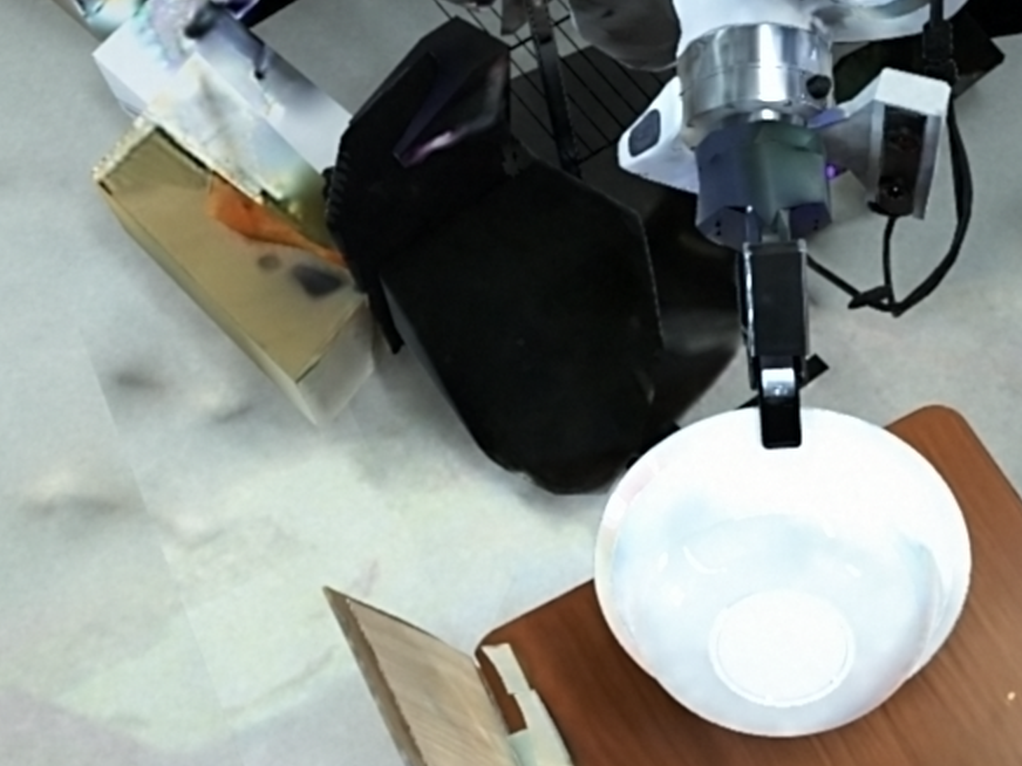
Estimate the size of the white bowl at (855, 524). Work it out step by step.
Actual size ≈ 18.1 cm
Edge pixels: (661, 683), (903, 441)
Apparent size = √((903 - 661)² + (683 - 441)²) = 342 px
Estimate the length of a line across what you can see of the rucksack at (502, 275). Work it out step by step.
Actual size ≈ 45.0 cm
Edge pixels: (351, 124), (646, 419)
Apparent size = √((646 - 351)² + (419 - 124)²) = 417 px
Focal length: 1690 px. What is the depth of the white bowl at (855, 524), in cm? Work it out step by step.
Depth = focal length · actual size / apparent size = 1690 · 18.1 / 342 = 89.4 cm
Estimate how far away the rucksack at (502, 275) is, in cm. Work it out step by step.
Depth = focal length · actual size / apparent size = 1690 · 45.0 / 417 = 182.4 cm
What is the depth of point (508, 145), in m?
1.910
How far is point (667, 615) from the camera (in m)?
0.872
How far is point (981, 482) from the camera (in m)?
1.060
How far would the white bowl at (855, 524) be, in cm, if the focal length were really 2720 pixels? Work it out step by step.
Depth = focal length · actual size / apparent size = 2720 · 18.1 / 342 = 144.0 cm
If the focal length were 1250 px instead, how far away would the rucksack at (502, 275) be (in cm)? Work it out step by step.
Depth = focal length · actual size / apparent size = 1250 · 45.0 / 417 = 134.9 cm
